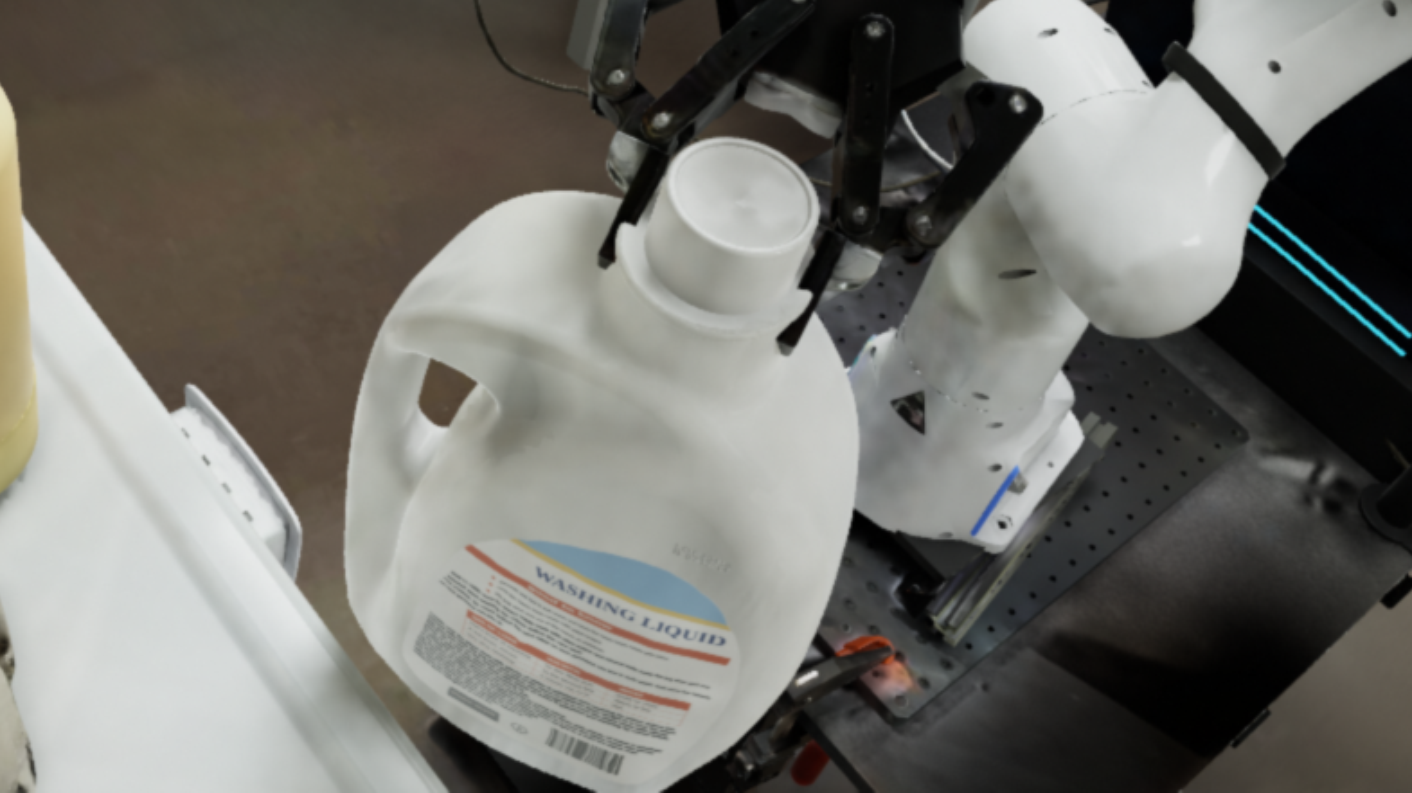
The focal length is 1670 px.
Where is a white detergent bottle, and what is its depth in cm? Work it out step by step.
Location: (589, 597)
Endpoints: (360, 388), (837, 566)
Span in pixels = √((837 − 360)² + (566 − 388)²) = 509 px
Real span ≈ 18.3 cm
Depth = focal length × real span / span in pixels = 1670 × 18.3 / 509 = 60.0 cm
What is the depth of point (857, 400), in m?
1.241
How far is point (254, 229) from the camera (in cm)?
235.9
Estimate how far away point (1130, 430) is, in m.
1.387
